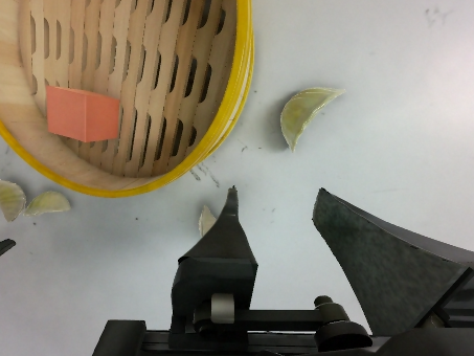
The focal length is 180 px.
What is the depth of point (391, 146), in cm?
14.7
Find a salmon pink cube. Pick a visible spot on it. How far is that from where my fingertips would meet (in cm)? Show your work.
Where the fingertips would meet: pixel (275, 200), depth ≈ 12.2 cm
Salmon pink cube: pixel (80, 109), depth ≈ 12.8 cm
Forward = object depth − fingertip depth = 12.8 − 12.2 = 0.6 cm
Right of the fingertips ≈ -13.8 cm
Down from the fingertips ≈ -6.4 cm
Distance = √(forward² + right² + down²) = √(0.6² + (-13.8)² + (-6.4)²) = 15.2 cm
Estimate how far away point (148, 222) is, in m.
0.218
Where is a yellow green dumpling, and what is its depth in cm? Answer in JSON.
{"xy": [307, 98], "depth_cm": 13.2}
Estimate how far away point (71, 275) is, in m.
0.274
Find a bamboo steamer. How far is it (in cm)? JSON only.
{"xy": [69, 30], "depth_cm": 15.2}
